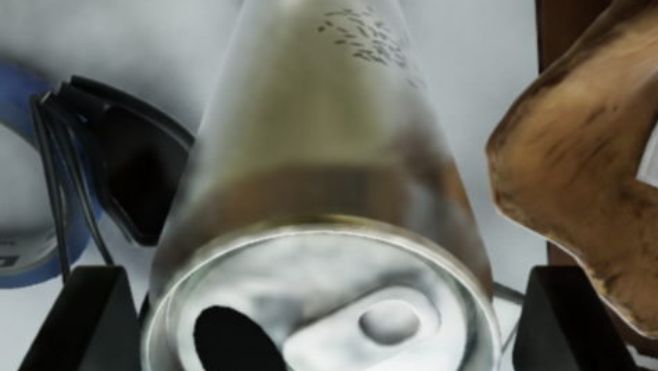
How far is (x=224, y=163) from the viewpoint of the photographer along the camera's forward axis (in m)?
0.094

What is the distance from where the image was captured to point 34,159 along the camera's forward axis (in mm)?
251

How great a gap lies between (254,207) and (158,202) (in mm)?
151

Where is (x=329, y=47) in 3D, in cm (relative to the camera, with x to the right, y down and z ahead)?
(0.0, -2.7, 12.3)

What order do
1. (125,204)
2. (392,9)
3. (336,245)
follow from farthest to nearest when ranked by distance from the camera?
(125,204) > (392,9) > (336,245)

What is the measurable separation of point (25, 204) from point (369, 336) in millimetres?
218

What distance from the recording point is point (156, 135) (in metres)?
0.221

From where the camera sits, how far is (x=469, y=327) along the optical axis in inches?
3.75

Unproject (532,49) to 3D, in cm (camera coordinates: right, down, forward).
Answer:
(7.4, -5.0, 22.8)

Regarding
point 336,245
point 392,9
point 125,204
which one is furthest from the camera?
point 125,204

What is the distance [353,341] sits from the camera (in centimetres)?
9.1

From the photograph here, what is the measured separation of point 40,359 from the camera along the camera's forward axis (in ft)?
0.247

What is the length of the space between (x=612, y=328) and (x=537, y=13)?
171 mm

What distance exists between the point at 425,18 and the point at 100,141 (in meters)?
0.119

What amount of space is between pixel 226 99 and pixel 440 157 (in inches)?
1.67

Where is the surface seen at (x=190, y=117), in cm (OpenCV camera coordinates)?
(-5.4, -2.6, 24.1)

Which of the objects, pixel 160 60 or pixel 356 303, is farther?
pixel 160 60

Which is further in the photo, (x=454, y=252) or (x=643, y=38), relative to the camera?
(x=643, y=38)

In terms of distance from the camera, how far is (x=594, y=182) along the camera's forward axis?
20.9 cm

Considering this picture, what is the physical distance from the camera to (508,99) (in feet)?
0.783

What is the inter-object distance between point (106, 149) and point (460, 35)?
13.0 cm

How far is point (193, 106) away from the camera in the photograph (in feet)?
0.783
